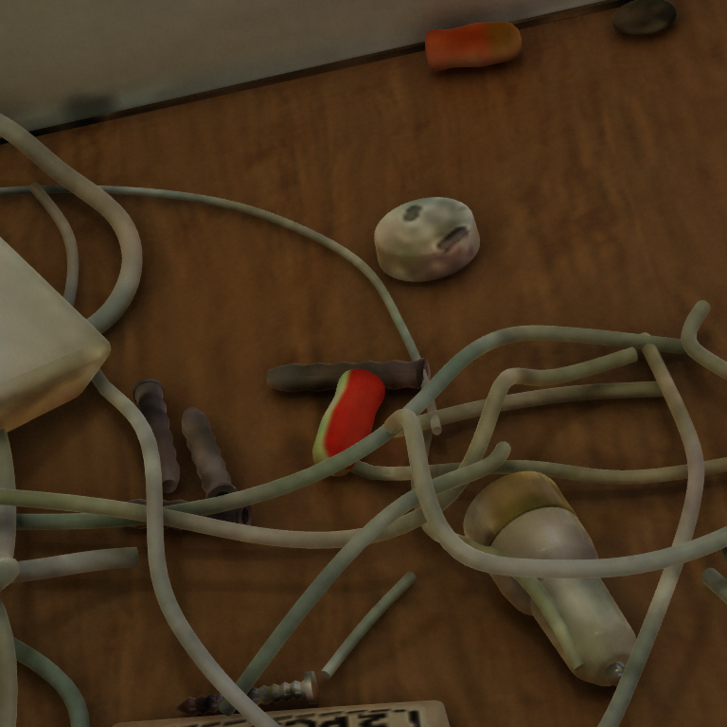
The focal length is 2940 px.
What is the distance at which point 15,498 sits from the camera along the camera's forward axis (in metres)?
0.64

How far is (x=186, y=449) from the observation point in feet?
2.27

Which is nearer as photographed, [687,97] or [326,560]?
[326,560]

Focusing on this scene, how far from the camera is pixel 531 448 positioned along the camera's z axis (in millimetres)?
667

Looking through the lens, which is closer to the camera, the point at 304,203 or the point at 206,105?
the point at 304,203

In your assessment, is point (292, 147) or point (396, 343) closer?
point (396, 343)

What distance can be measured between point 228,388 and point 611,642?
151mm

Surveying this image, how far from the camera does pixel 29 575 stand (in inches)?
24.98

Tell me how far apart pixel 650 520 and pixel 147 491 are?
10.9 centimetres

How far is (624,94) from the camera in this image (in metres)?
0.78

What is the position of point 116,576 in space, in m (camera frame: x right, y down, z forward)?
(-0.055, 0.048, 0.660)

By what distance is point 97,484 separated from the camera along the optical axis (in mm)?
688

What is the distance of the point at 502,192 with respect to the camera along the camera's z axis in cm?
75.1

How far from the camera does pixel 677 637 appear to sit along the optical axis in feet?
2.00

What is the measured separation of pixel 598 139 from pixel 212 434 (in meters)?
0.14

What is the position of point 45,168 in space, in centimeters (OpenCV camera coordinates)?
(-8.4, -5.2, 78.0)
